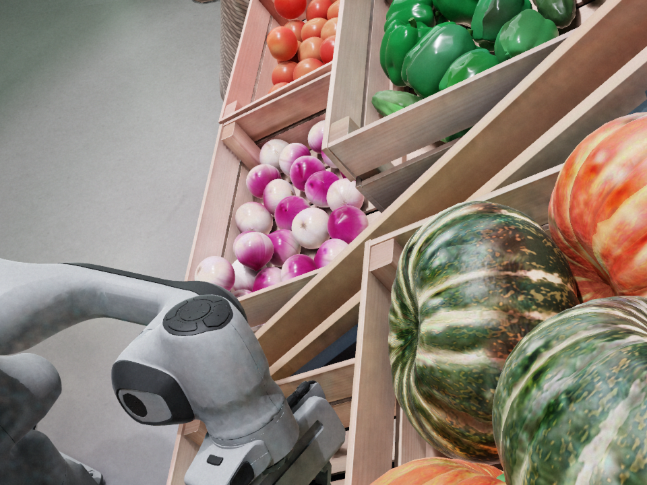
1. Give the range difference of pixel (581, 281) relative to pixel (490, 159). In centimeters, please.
-18
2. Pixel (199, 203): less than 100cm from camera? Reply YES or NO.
NO.
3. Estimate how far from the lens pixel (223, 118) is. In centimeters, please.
156
